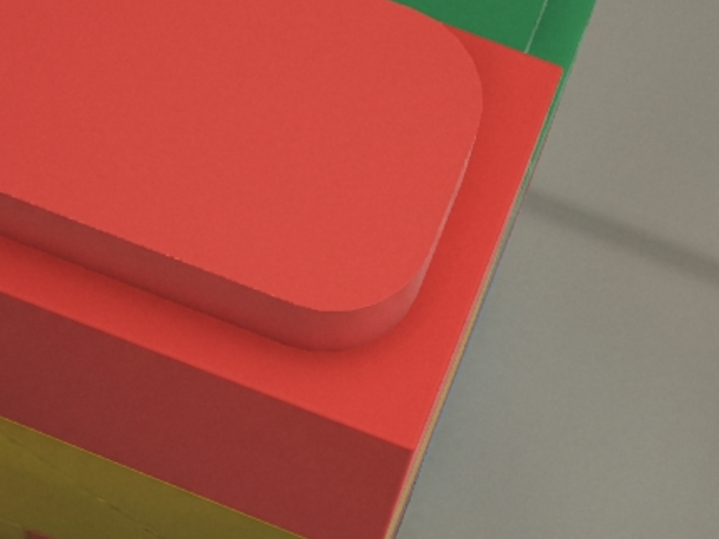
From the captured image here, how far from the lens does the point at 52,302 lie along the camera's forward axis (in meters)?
0.942

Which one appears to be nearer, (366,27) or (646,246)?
(366,27)

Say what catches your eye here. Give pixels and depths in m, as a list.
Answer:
- red block (66, 121): 0.920 m

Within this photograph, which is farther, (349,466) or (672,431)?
(672,431)

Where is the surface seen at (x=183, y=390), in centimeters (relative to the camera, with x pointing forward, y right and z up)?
(96.7, -6.1, -4.2)

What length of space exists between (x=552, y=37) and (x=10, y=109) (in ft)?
1.035

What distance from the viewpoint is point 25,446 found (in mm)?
1109

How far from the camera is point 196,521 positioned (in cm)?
111.4

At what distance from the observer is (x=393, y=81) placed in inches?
36.81

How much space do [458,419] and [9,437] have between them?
509 mm

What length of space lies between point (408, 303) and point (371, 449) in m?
0.053

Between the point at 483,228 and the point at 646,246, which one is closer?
the point at 483,228

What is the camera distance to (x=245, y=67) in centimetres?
93.2

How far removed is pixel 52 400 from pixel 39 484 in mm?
127

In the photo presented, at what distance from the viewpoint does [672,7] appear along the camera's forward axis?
66.17 inches

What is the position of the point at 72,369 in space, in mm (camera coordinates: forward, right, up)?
(991, -103, -36)

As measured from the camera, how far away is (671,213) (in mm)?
1633

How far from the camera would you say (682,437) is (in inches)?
62.35
